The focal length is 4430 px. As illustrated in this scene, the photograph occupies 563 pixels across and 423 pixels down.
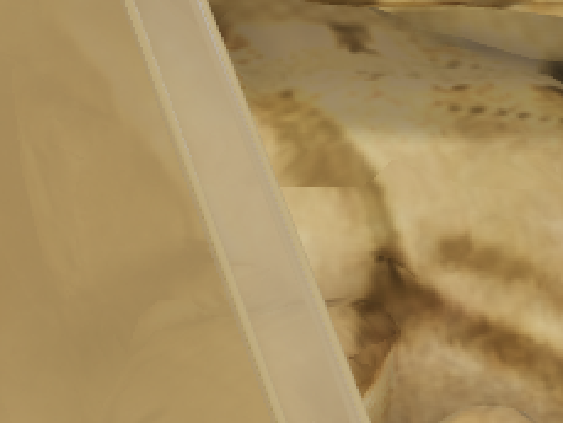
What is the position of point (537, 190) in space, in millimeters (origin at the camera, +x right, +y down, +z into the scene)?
(45, -4, 788)

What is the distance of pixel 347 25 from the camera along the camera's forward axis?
32.41 inches

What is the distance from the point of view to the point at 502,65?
81.8 cm

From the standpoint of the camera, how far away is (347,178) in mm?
794

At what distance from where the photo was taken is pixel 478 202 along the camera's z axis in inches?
31.15

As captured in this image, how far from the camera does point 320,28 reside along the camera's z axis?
32.33 inches

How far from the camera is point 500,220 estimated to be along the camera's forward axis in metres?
0.792

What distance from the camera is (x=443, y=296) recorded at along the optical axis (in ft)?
2.633

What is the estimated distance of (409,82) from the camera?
0.811m

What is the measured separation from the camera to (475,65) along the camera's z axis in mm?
817
